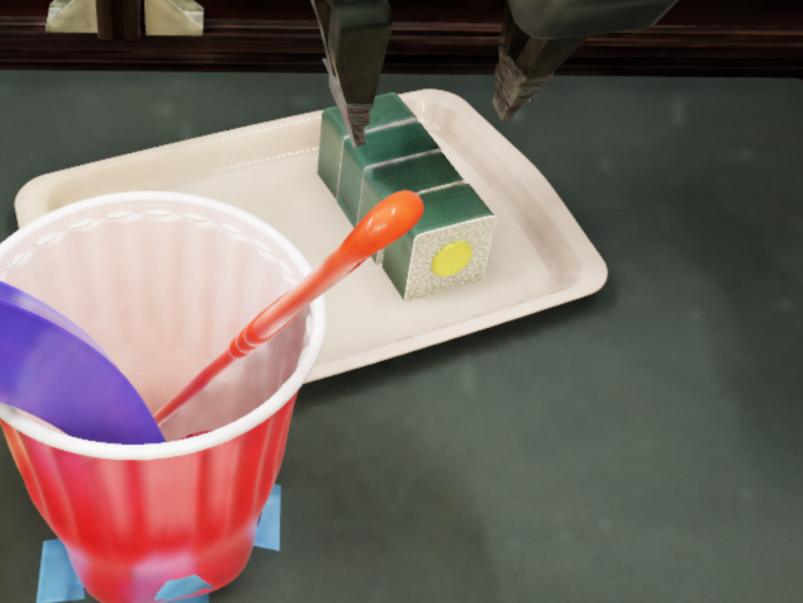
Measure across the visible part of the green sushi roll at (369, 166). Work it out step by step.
Real size ≈ 4.7 cm
Opposite edges: (337, 194), (419, 123)
Apparent size = sqrt((419 - 337)^2 + (194 - 123)^2) = 108 px
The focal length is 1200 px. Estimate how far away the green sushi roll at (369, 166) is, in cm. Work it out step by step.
Distance from the camera = focal length * real size / apparent size = 1200 * 4.7 / 108 = 52.2 cm
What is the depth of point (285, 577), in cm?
39.6
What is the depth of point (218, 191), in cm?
53.2
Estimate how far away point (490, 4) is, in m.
0.620
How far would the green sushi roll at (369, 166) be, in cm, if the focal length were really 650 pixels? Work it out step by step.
Distance from the camera = focal length * real size / apparent size = 650 * 4.7 / 108 = 28.3 cm
